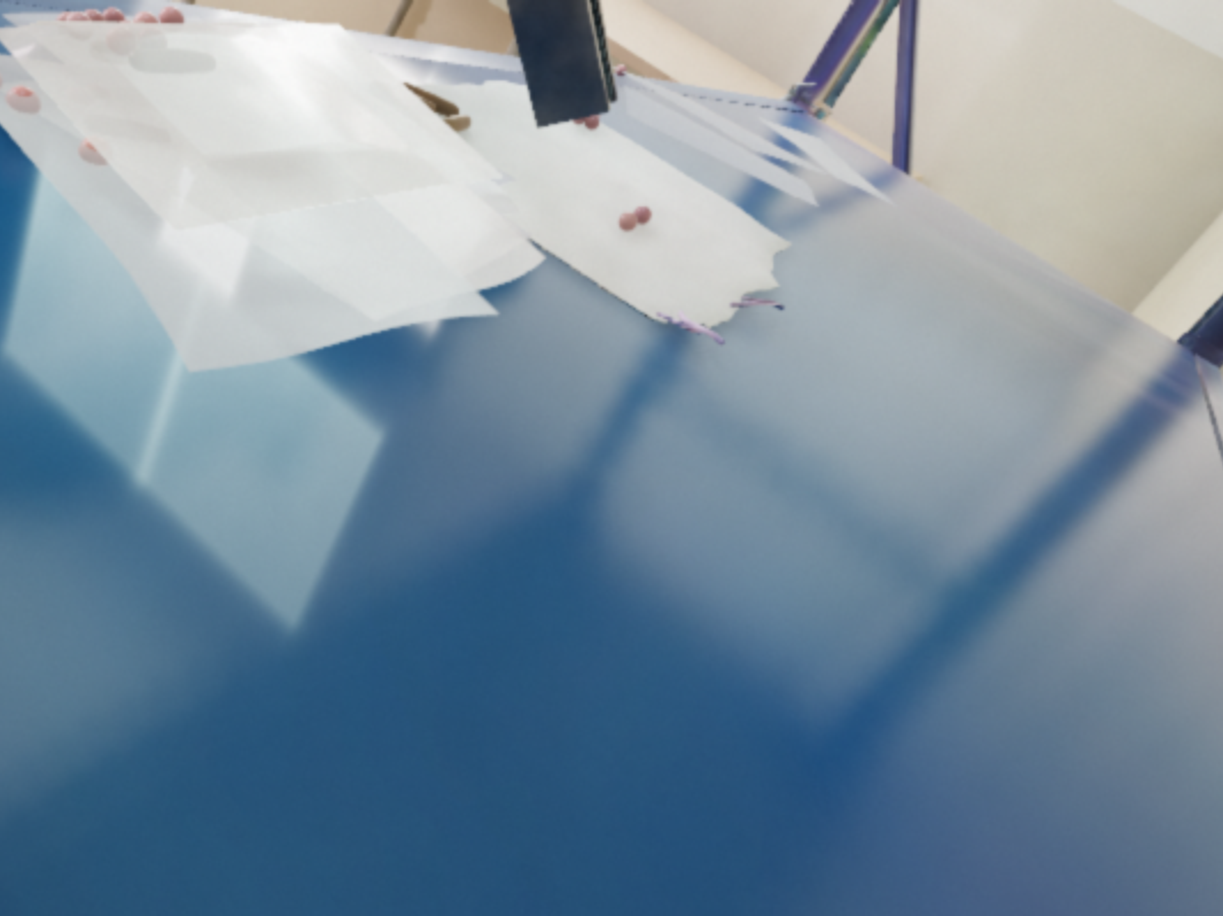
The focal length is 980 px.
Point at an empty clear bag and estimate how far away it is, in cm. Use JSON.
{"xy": [650, 111], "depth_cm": 50.6}
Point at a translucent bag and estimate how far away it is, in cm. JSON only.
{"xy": [283, 90], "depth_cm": 21.7}
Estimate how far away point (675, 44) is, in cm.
152.8
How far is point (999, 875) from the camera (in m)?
0.154
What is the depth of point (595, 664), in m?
0.150
